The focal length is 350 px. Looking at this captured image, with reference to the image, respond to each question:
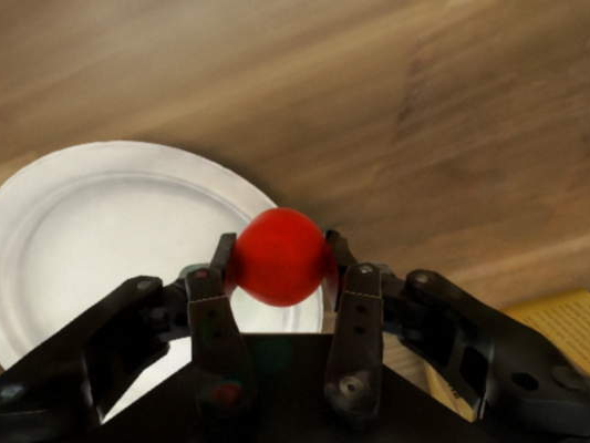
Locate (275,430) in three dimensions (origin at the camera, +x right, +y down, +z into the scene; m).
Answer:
(-0.004, 0.041, 0.068)

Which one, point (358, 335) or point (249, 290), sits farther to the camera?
point (249, 290)

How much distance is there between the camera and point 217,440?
66 millimetres

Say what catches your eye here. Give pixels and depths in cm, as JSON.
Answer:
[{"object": "red rounded toy", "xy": [279, 251], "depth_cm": 14.0}]

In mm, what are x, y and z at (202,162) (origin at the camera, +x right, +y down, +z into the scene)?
(-49, -31, 179)

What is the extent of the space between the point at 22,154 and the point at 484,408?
239mm

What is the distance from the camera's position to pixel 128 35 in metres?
0.17

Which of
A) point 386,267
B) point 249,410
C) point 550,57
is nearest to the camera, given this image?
point 249,410

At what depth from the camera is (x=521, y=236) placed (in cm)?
23.0

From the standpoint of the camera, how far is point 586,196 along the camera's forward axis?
0.728 feet

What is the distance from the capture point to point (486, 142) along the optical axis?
0.20m

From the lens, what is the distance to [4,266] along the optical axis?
200 millimetres

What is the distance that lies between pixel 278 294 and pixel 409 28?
0.15m

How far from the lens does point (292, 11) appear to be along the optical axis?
6.80 inches

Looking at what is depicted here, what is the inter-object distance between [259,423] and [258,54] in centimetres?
16.7

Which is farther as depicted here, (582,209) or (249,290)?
(582,209)

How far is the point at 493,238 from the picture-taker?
9.03 inches

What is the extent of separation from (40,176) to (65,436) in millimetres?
151
